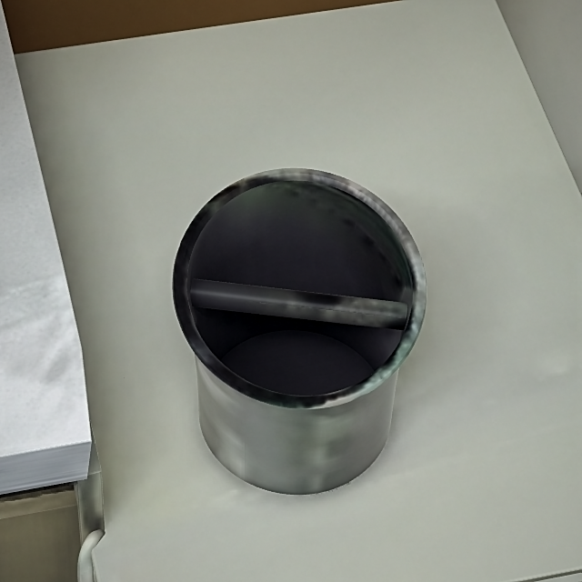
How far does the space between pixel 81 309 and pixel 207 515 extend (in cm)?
21.0

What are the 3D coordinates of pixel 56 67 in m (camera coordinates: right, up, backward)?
(-0.200, 0.191, -1.707)

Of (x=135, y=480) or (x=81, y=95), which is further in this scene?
(x=81, y=95)

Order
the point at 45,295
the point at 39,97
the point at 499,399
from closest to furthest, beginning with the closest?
the point at 45,295 < the point at 499,399 < the point at 39,97

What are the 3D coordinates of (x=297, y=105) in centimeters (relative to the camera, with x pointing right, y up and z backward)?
(0.6, 15.6, -169.0)

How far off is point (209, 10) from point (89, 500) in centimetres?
67.5

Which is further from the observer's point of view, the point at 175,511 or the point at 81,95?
the point at 81,95

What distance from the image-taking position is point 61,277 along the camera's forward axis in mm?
1404

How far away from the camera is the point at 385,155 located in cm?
166.0

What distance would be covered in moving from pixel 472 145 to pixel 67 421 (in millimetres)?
500

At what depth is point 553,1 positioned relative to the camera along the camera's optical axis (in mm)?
1633

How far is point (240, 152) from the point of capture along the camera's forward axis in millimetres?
1655

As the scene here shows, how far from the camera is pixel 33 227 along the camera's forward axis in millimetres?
1431

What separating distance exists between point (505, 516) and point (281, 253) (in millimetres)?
250

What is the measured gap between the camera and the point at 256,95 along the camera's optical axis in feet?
5.563

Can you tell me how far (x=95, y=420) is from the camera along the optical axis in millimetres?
1484

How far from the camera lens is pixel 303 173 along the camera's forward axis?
4.593ft
